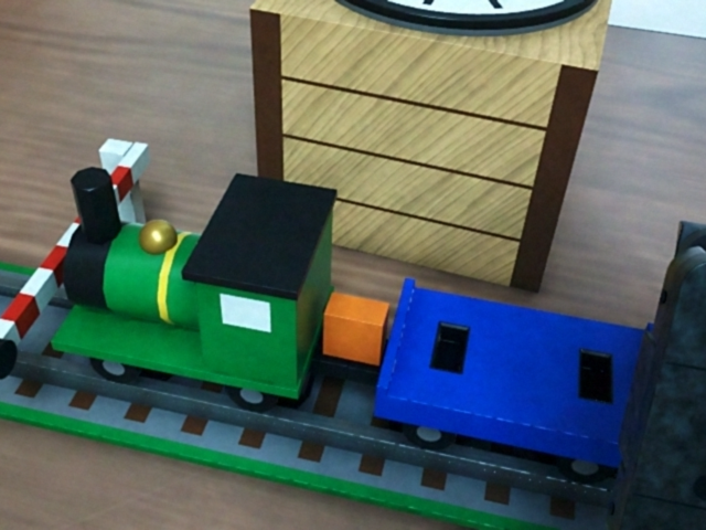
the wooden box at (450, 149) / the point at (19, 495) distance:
22.2 centimetres.
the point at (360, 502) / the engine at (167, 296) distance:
10.5 centimetres.
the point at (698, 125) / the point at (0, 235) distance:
41.4 centimetres.
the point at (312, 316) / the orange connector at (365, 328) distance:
2.0 centimetres.
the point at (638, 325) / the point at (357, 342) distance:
15.4 centimetres.
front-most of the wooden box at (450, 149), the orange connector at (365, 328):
The orange connector.
